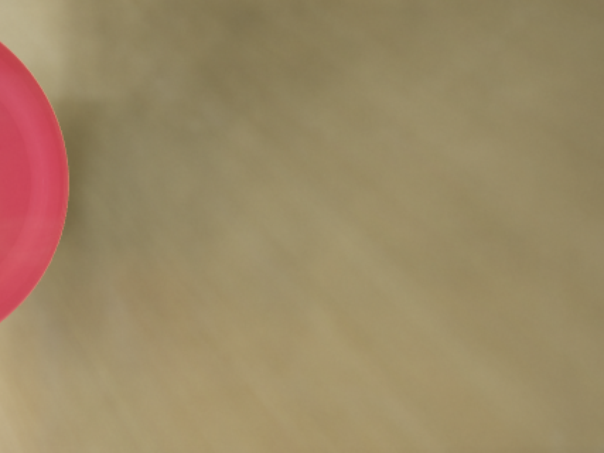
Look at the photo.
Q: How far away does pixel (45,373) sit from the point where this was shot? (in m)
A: 0.160
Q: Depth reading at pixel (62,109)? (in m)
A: 0.157
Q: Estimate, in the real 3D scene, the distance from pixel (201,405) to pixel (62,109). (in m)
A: 0.065
